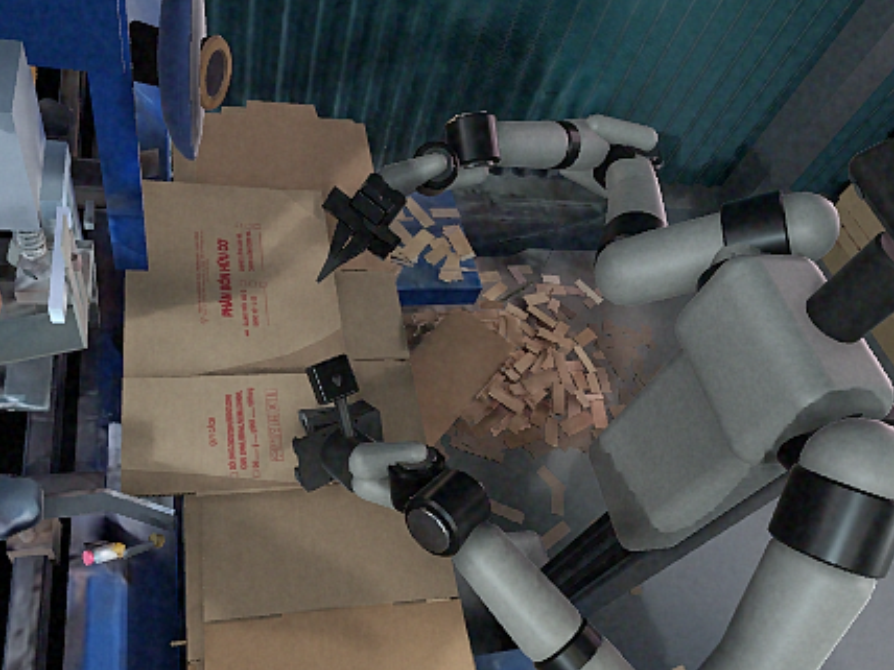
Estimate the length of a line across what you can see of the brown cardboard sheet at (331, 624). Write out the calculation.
Real size ~ 27.1 cm
Opposite edges: (204, 646), (461, 603)
Size in the image = sqrt((461 - 204)**2 + (646 - 603)**2) = 261 px
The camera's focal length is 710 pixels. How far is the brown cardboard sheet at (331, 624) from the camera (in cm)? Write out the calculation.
Distance = focal length * real size / size in the image = 710 * 27.1 / 261 = 73.7 cm
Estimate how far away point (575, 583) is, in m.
1.294
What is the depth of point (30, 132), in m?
0.553
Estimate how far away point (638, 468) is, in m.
0.914
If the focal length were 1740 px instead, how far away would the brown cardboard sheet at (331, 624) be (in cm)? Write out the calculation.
Distance = focal length * real size / size in the image = 1740 * 27.1 / 261 = 180.7 cm
